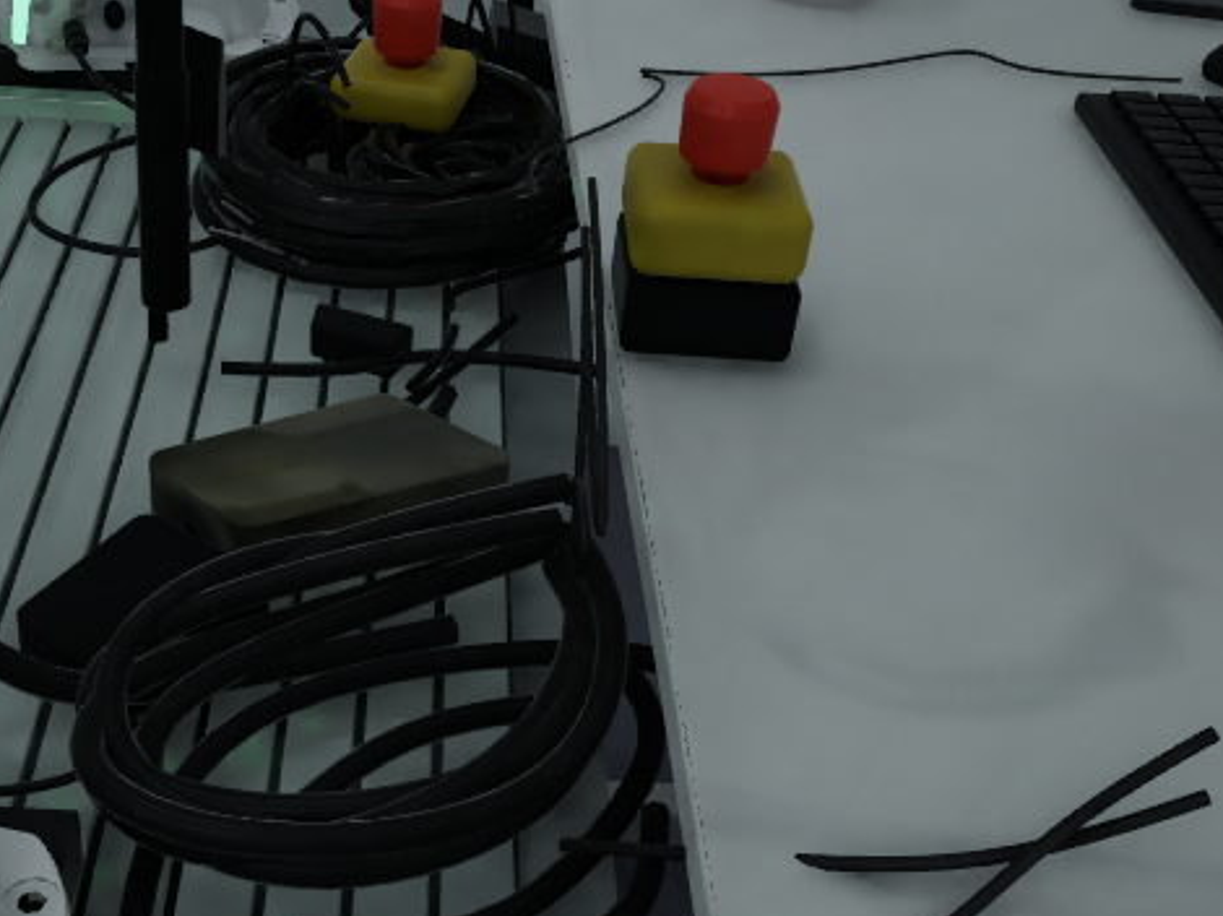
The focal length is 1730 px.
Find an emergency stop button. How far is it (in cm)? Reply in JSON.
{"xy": [696, 290], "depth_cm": 72.4}
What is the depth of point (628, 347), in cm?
74.1
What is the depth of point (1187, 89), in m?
1.046
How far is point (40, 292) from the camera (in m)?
0.913
